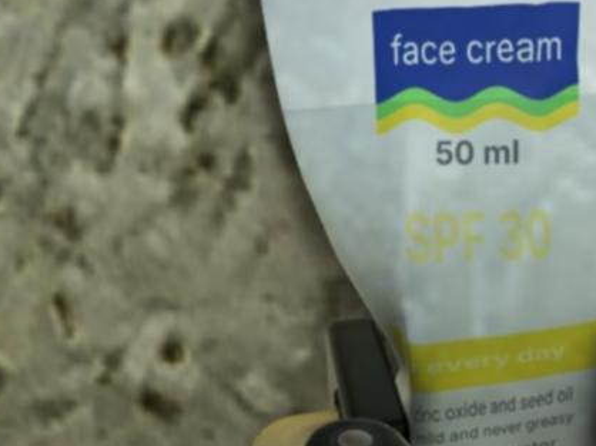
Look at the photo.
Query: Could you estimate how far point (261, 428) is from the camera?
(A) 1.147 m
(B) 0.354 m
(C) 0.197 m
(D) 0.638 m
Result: (C) 0.197 m
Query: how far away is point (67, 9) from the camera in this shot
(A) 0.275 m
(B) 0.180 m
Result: (B) 0.180 m
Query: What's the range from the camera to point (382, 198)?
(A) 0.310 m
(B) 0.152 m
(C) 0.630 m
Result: (B) 0.152 m
